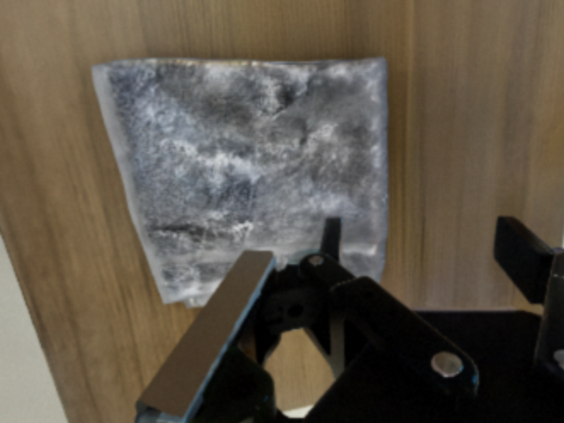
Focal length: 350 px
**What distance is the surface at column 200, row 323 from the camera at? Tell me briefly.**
Around 89mm.

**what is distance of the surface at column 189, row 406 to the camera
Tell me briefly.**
Close to 71mm.

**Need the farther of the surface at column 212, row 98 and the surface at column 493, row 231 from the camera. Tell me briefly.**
the surface at column 493, row 231

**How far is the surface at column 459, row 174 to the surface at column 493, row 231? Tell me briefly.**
Just about 69mm.

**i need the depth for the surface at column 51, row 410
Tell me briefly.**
1271mm, roughly.

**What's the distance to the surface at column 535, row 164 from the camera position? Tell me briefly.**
Roughly 259mm.

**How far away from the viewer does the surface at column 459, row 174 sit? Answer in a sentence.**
It's about 263mm away.

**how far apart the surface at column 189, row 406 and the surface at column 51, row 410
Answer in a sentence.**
They're about 1445mm apart.

